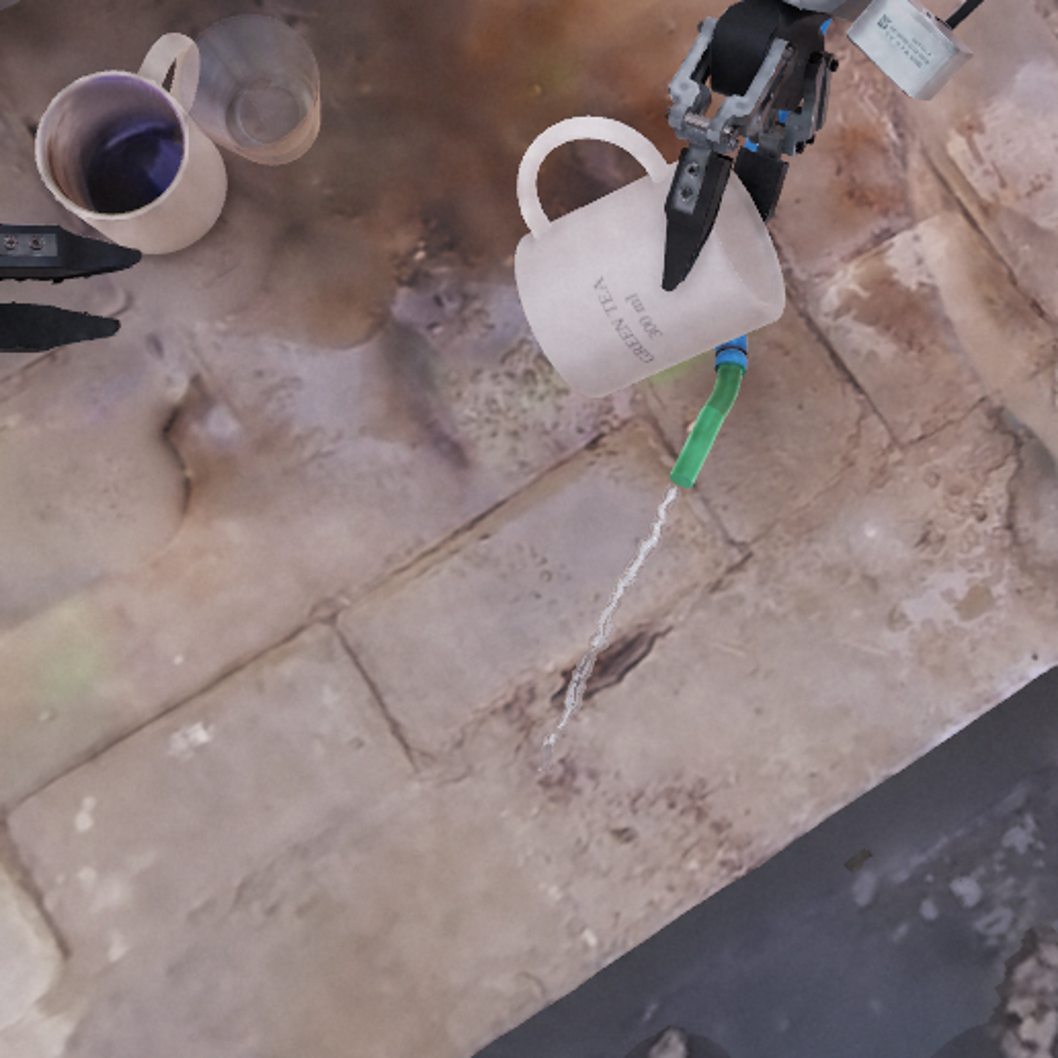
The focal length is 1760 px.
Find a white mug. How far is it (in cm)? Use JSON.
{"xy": [560, 283], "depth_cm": 76.8}
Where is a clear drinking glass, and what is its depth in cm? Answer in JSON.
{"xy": [261, 115], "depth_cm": 102.3}
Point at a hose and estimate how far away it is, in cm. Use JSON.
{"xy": [692, 454], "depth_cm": 92.6}
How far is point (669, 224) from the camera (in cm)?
73.9
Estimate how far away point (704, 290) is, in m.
0.749
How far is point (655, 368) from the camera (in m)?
0.788
